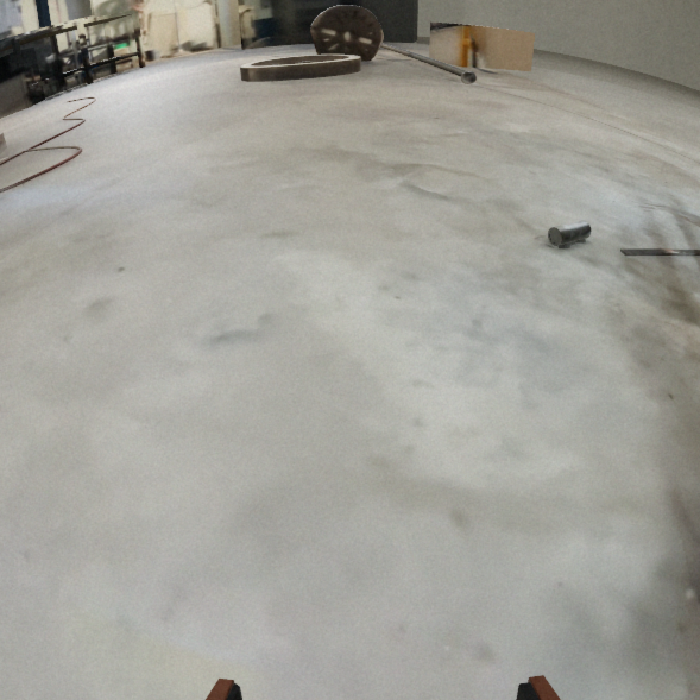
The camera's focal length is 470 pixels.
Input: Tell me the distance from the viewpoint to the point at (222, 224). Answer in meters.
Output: 0.814 m
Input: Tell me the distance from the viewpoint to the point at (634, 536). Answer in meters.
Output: 0.331 m
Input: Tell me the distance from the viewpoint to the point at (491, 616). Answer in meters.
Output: 0.294 m
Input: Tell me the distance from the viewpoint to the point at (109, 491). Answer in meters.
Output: 0.390 m
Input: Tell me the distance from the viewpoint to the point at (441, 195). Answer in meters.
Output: 0.882 m
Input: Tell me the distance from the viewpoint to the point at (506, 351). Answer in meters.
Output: 0.520 m
